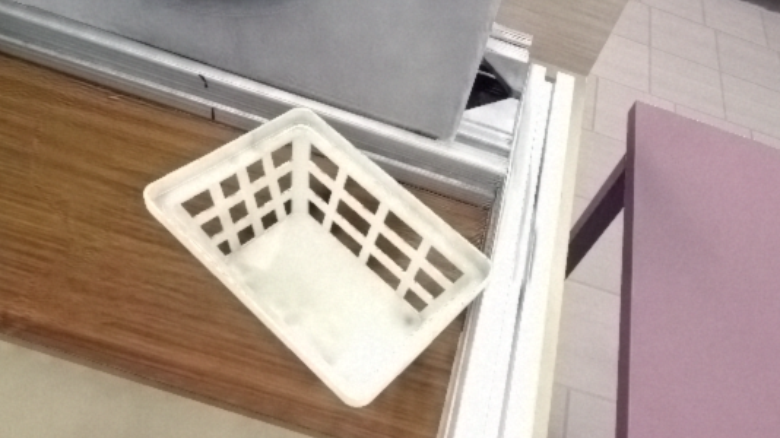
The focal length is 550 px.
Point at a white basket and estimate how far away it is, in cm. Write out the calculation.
Location: (295, 289)
Edges: (226, 144), (429, 343)
Size in pixels = √((429 − 226)² + (343 − 144)²) = 284 px
Real size ≈ 15.1 cm
Depth = focal length × real size / size in pixels = 550 × 15.1 / 284 = 29.2 cm
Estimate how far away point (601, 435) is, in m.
1.246
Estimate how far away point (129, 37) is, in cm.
34.0
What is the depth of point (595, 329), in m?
1.398
